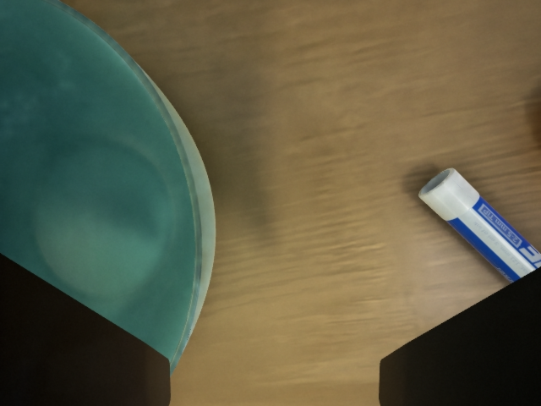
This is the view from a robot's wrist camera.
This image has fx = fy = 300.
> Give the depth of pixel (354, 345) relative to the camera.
Around 15.1 cm.
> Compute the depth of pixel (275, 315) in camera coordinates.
Maybe 15.7 cm.
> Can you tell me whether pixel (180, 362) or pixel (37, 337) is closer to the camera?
The closer one is pixel (37, 337).
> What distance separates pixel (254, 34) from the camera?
Estimated at 15.0 cm.
